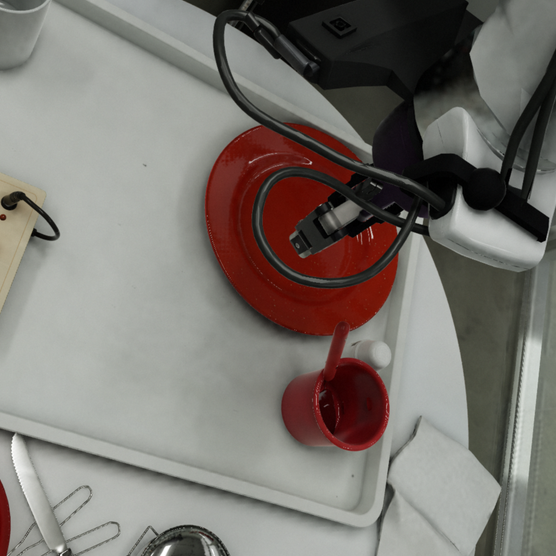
How far off is the red utensil located at [325, 406] from whoever took this picture?
74.0cm
What distance separates the red mug located at [354, 402] from the camera?
74.2cm
Farther one, the spot at [156, 87] or the red handled knife located at [38, 507]?
the spot at [156, 87]
Out of the spot at [16, 551] and the spot at [547, 154], which is closer in?
the spot at [547, 154]
Find the depth of the spot at [53, 400].
61.9cm
How much distance separates the camera from the spot at [103, 362]?
64.9cm
If you stretched a string from the red mug located at [354, 402] straight to the red handled knife located at [38, 507], how long would it be?
33.2cm
